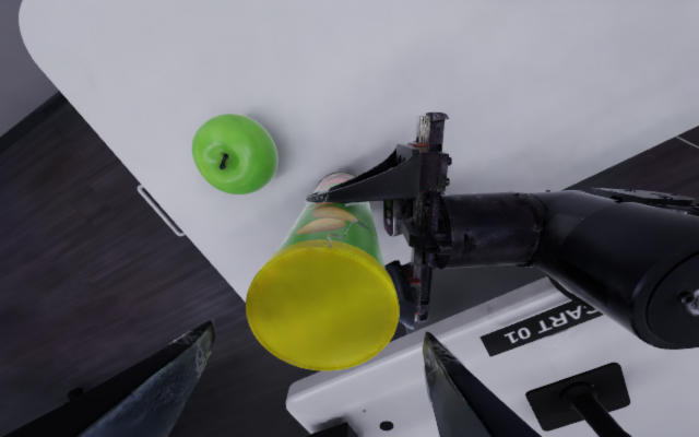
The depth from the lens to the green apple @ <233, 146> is 217 millimeters.
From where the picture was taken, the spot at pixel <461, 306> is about 474 millimeters away.
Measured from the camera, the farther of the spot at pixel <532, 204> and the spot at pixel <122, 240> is the spot at pixel <122, 240>.
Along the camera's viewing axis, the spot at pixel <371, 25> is 243 millimeters out.
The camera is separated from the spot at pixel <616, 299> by 113 millimeters.
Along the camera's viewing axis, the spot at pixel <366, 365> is 302 millimeters out.
